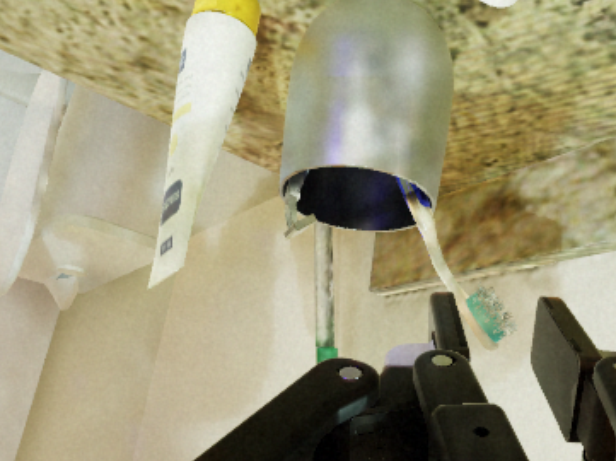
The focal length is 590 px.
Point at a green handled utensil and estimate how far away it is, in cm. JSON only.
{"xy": [325, 287], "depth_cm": 54.3}
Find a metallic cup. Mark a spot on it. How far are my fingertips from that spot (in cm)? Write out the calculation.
Where the fingertips would meet: pixel (492, 326), depth ≈ 16.6 cm
Metallic cup: pixel (403, 84), depth ≈ 27.2 cm
Ahead = object depth − fingertip depth = 27.2 − 16.6 = 10.6 cm
Right of the fingertips ≈ -1.7 cm
Down from the fingertips ≈ -9.6 cm
Distance = √(ahead² + right² + down²) = √(10.6² + (-1.7)² + (-9.6)²) = 14.4 cm
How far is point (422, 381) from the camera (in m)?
0.113
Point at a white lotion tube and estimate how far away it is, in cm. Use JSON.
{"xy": [222, 41], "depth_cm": 29.9}
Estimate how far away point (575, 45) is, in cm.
33.0
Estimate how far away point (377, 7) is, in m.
0.285
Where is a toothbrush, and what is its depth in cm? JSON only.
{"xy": [473, 313], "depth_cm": 26.3}
